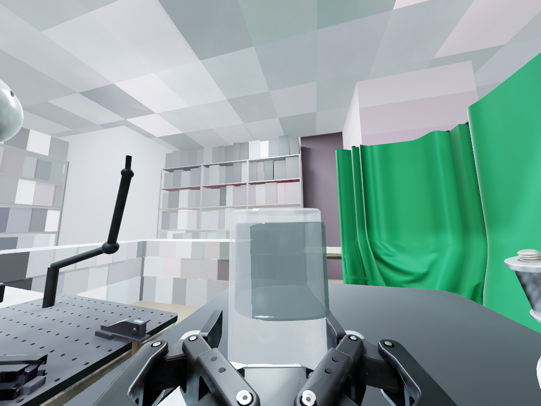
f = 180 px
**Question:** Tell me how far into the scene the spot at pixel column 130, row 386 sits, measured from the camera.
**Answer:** About 0.077 m

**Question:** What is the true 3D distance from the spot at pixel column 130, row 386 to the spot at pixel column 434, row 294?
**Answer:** About 0.728 m

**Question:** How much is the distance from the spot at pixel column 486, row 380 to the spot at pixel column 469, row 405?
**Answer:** About 0.065 m

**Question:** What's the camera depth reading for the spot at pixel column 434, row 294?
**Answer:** About 0.525 m

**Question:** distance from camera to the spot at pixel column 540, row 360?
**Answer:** About 0.085 m

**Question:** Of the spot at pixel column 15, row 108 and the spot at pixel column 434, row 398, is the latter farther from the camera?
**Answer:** No

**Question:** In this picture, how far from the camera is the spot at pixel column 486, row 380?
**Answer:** About 0.234 m

